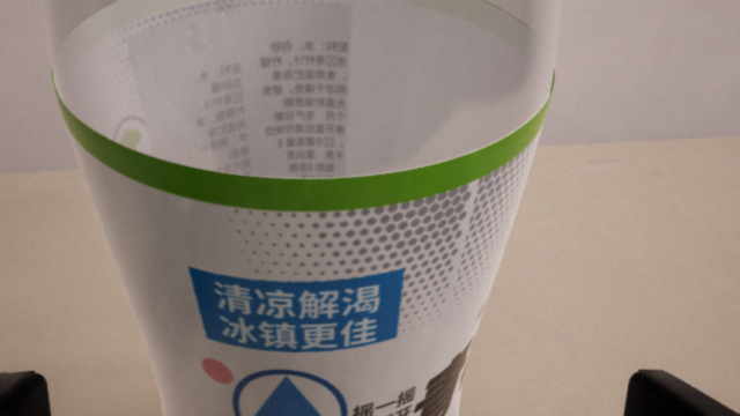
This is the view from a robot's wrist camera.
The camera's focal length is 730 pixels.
pixel (90, 272) left or right of hand: left
remaining stroke from the gripper tips to pixel (715, 201): 19 centimetres
lateral correction for pixel (597, 407): right: 8 centimetres
forward gap from fingertips along the gripper's pointing direction to pixel (597, 407): 8 centimetres
lateral correction for pixel (715, 201): right
